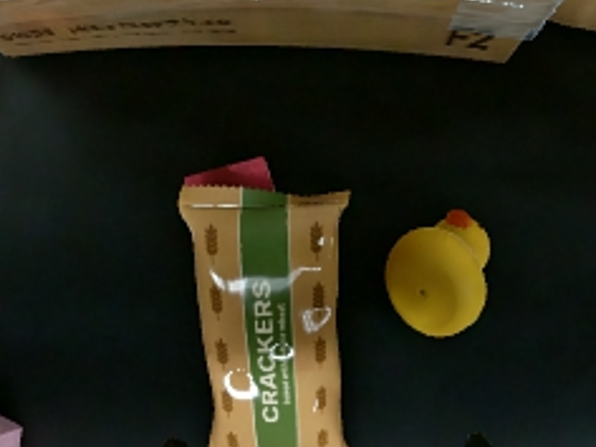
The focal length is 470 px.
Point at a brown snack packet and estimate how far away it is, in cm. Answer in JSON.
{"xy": [266, 375], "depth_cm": 17.2}
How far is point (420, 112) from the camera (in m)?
0.228
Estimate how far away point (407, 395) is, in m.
0.198
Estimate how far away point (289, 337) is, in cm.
17.0
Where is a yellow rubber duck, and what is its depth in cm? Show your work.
Pixel: (423, 294)
Endpoints: (438, 222), (438, 335)
Size in pixels = 335 − 222 = 113 px
Physical size ≈ 4.7 cm
Distance = focal length × physical size ÷ size in pixels = 470 × 4.7 ÷ 113 = 19.5 cm
